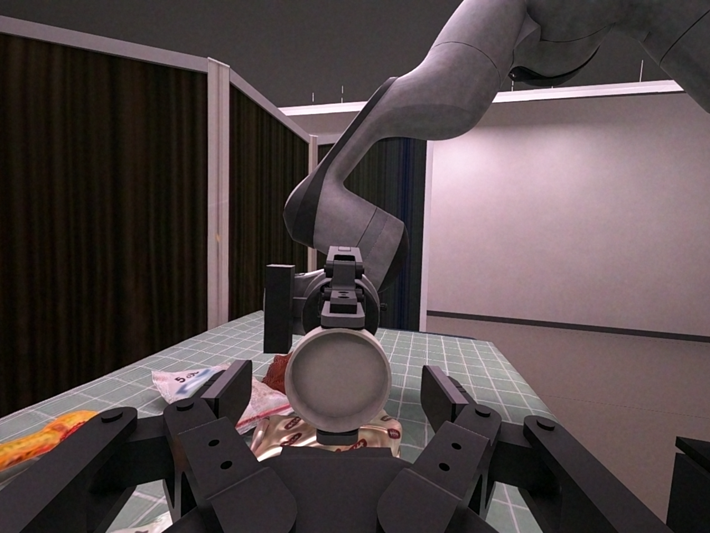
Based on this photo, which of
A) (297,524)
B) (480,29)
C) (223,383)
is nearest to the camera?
(297,524)

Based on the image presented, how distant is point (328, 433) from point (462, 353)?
0.587 m

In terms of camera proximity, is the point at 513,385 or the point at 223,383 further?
the point at 513,385

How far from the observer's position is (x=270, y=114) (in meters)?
0.957

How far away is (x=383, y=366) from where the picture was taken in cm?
14.7

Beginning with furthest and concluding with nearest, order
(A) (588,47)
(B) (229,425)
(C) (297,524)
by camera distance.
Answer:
(A) (588,47)
(B) (229,425)
(C) (297,524)

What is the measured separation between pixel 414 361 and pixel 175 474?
0.558m

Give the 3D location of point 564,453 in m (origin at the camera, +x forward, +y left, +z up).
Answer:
(0.078, -0.059, -0.053)

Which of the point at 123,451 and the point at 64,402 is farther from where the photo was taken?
the point at 64,402

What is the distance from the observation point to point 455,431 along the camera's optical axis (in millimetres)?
77

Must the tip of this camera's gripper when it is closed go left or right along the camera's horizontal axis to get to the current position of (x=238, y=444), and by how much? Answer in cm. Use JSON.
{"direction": "left", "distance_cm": 2.0}

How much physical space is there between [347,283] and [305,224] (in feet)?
0.650

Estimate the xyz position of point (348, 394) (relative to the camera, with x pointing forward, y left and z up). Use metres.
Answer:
(0.146, 0.004, -0.068)

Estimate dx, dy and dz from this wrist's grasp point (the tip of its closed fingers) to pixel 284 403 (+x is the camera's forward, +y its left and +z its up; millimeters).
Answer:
(217, 84, -124)

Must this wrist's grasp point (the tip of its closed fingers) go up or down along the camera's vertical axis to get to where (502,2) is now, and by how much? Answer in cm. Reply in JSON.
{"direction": "up", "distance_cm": 37.1}

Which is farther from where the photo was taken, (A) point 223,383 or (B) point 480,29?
(B) point 480,29

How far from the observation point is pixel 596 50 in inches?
15.03

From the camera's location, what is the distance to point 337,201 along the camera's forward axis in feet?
1.159

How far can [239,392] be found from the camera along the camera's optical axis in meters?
0.119

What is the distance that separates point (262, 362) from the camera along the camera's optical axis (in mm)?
543

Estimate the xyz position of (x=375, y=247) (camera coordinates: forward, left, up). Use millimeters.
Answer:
(356, -26, 24)

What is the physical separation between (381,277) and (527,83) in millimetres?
383

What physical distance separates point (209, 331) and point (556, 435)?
0.756 m

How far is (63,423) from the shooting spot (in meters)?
0.295

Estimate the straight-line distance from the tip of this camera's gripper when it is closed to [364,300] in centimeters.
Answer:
6.6

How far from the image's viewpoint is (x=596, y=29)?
0.325 m

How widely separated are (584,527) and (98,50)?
1090mm
